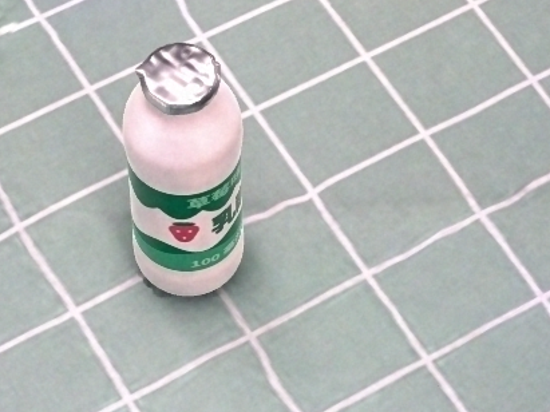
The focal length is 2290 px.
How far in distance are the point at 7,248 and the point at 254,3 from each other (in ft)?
0.44

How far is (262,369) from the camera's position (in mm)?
772

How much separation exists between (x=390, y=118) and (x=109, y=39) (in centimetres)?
10.8

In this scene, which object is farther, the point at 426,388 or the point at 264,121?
the point at 264,121

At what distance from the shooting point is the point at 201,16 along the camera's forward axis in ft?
2.77

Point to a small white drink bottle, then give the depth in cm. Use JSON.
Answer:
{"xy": [178, 189], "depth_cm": 71.9}

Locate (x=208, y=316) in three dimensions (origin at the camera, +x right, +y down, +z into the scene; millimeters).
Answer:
(-23, 38, 782)

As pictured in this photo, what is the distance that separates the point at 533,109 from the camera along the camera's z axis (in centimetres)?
82.6

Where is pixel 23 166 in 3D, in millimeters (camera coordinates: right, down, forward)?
(-89, -14, 811)

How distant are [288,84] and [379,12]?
0.153ft

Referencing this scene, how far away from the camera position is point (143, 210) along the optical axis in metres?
0.74

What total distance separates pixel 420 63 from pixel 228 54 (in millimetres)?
71

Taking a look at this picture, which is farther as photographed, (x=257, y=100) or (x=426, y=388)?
(x=257, y=100)

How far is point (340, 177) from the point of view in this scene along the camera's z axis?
811mm

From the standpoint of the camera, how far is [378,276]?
79.1cm

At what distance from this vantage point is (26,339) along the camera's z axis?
2.548 ft

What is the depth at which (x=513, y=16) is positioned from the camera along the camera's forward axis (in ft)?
2.78
